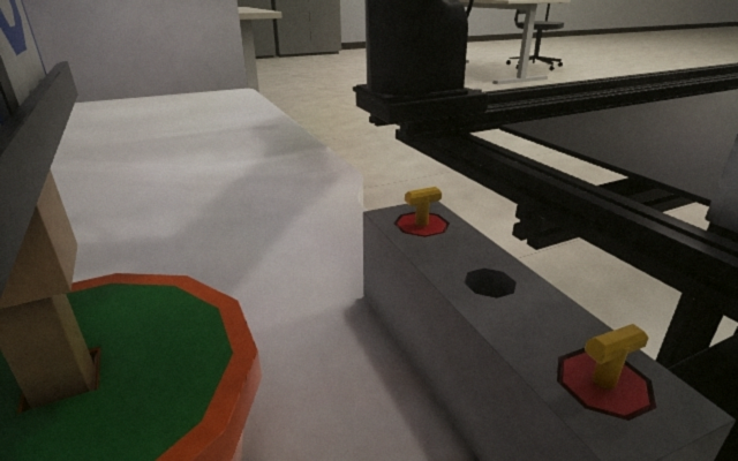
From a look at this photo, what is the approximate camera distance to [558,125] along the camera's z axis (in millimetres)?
480

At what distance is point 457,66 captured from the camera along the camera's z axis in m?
0.443

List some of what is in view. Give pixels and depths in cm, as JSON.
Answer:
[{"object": "yellow handle", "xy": [590, 379], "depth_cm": 11.2}]

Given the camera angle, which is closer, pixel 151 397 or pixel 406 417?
pixel 151 397

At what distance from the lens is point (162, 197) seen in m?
0.319

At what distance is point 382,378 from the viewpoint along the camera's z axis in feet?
0.561

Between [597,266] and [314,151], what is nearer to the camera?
[314,151]

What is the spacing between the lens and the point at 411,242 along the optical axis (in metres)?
0.172

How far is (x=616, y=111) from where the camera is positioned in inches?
20.96

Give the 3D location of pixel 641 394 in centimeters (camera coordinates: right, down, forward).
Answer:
(6.5, 3.9, 10.8)

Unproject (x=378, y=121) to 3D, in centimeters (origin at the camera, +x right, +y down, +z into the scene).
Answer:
(1.1, -11.8, 49.2)

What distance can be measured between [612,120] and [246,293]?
0.453 m

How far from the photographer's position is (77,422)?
0.324 feet

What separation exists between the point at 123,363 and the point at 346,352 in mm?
88

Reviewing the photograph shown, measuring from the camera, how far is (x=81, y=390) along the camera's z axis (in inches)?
4.25

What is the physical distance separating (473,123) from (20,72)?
1.385 feet

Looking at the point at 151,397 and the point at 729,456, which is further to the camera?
the point at 729,456

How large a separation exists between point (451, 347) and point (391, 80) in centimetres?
33.3
